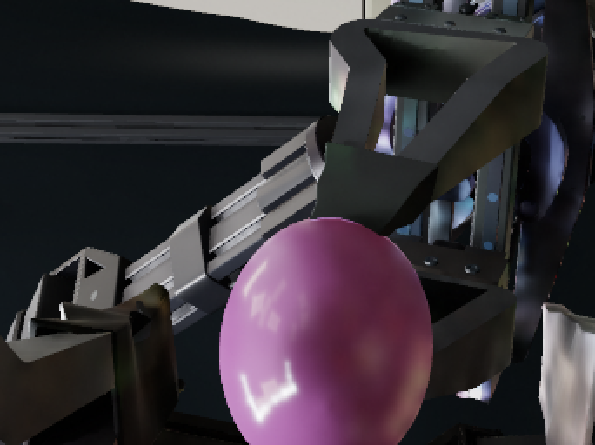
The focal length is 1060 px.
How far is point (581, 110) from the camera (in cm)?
29.5
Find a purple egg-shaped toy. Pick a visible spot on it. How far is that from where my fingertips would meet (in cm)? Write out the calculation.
Where the fingertips would meet: at (358, 349), depth ≈ 16.9 cm
Purple egg-shaped toy: at (308, 353), depth ≈ 17.7 cm
Ahead = object depth - fingertip depth = 17.7 - 16.9 = 0.8 cm
Right of the fingertips ≈ -0.8 cm
Down from the fingertips ≈ 0.2 cm
Distance = √(ahead² + right² + down²) = √(0.8² + (-0.8)² + 0.2²) = 1.1 cm
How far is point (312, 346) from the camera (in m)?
0.177
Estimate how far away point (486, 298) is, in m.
0.275
